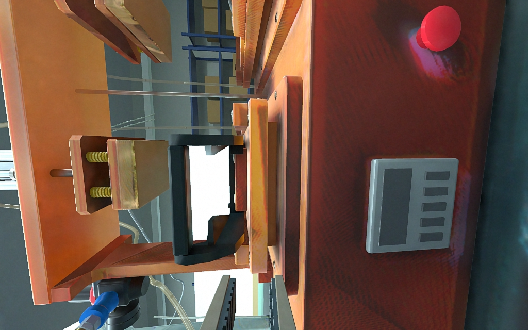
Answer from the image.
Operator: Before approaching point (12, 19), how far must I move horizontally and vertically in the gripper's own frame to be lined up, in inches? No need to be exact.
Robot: The in-plane displacement from the gripper axis to point (12, 19) amounts to 8 in to the left and 7 in up.
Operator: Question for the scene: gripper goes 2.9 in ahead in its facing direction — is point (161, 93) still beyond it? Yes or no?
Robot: Yes
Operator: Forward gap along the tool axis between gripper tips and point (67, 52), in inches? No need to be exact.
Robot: Measured along the approach axis, the fingertips are short of point (67, 52) by 5 in.
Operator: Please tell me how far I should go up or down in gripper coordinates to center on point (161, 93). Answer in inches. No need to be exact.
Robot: The up/down move of the end effector in its own frame that lines it up with point (161, 93) is 5 in up.
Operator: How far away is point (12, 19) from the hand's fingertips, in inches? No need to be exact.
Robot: The straight-line distance between the gripper tips and point (12, 19) is 11 in.
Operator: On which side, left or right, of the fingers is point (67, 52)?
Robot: Aligning the TCP with point (67, 52) requires a shift to the left.
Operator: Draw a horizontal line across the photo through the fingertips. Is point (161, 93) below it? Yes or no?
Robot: No.
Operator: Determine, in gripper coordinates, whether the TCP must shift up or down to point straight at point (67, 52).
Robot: In the gripper's own frame, the vertical direction toward point (67, 52) is up.
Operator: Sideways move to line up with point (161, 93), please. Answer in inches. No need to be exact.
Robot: For the fingers to line up with point (161, 93), the hand should shift 5 in to the left.
